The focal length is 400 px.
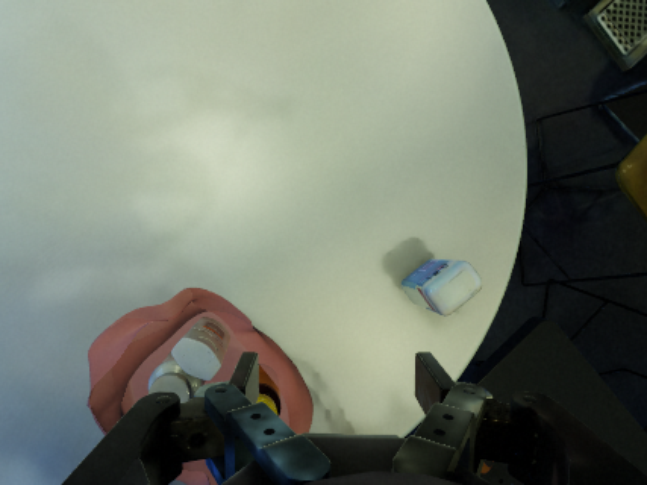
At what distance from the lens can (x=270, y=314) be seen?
1.630 ft

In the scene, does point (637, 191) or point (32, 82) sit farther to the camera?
point (637, 191)

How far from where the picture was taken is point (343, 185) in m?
0.512

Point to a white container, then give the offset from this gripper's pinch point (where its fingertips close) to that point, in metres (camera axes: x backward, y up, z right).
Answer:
[215, 325], offset (-0.268, -0.036, -0.132)

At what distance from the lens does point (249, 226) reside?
0.494m

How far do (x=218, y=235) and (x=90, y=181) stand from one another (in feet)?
0.536

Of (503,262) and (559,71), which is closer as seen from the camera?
(503,262)

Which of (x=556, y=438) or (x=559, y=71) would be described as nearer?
(x=556, y=438)

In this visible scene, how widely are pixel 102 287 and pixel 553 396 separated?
2.010 feet

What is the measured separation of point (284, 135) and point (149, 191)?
17.8cm

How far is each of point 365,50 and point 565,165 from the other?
5.146ft

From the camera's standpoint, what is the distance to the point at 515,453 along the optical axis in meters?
0.133

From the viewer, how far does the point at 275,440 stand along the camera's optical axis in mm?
103

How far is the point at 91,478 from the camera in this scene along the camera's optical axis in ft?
0.310

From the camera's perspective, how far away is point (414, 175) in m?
0.525

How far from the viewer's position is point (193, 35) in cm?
48.7

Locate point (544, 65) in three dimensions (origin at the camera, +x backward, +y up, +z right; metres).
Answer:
(-1.714, 0.747, 0.935)

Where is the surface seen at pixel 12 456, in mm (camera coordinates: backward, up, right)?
(-453, -248, -359)
